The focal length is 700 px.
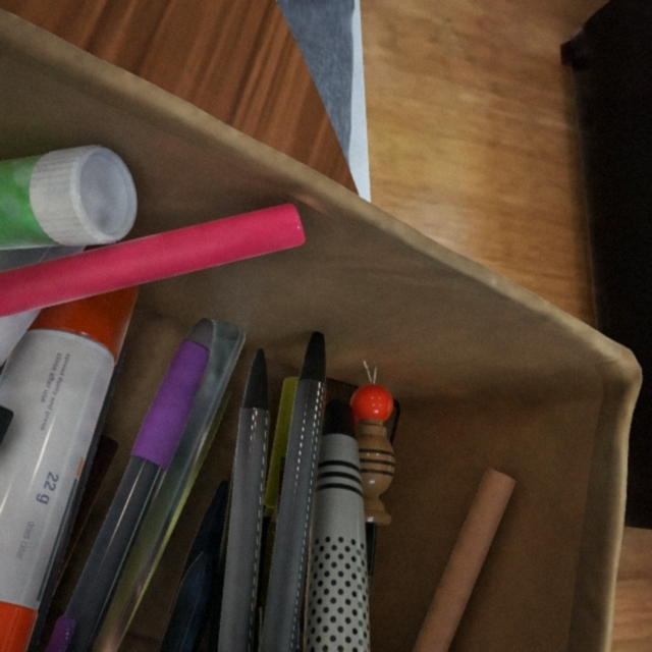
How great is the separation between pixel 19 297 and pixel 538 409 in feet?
0.427

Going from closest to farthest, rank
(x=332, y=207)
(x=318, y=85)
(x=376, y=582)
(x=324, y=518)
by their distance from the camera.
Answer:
(x=332, y=207) → (x=324, y=518) → (x=376, y=582) → (x=318, y=85)

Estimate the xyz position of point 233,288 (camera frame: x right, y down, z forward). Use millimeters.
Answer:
(-25, -10, 193)

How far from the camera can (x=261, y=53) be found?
0.858ft

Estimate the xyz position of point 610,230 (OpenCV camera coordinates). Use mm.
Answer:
(646, -216, 1596)

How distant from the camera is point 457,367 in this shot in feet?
0.651

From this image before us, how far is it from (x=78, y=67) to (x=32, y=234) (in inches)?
1.51

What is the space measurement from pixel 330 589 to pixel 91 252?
101mm

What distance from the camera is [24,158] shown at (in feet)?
0.474

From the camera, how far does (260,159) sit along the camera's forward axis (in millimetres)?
133

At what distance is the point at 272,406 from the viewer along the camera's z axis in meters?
0.231

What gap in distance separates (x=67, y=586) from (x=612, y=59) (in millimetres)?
1722

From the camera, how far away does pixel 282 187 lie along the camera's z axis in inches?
5.52

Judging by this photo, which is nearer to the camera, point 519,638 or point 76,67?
point 76,67

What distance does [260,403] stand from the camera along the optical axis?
0.197m

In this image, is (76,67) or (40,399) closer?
(76,67)

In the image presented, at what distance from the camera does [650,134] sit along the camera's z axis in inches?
59.06
